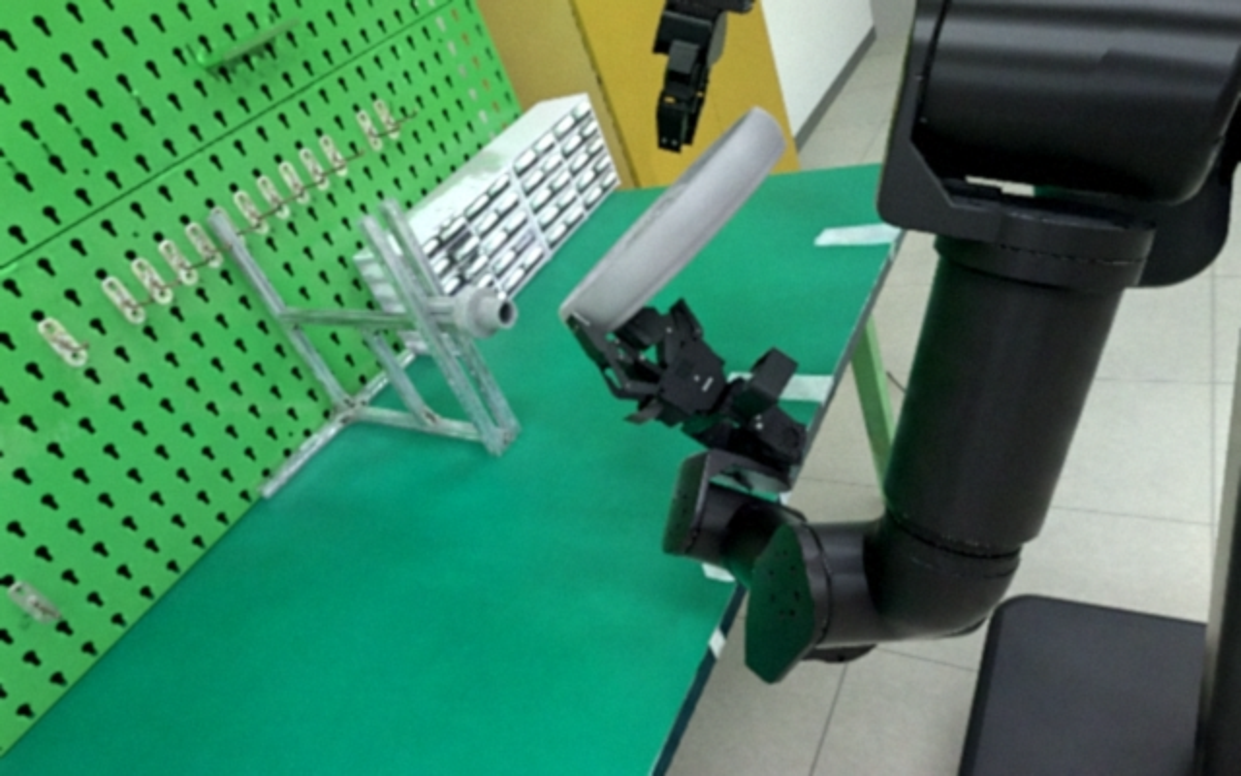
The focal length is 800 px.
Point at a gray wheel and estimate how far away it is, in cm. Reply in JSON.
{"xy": [642, 276], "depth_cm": 70.4}
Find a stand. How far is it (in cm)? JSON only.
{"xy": [483, 323], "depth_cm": 101.1}
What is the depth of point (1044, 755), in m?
1.150
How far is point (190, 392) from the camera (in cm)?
124.9
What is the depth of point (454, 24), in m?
1.668
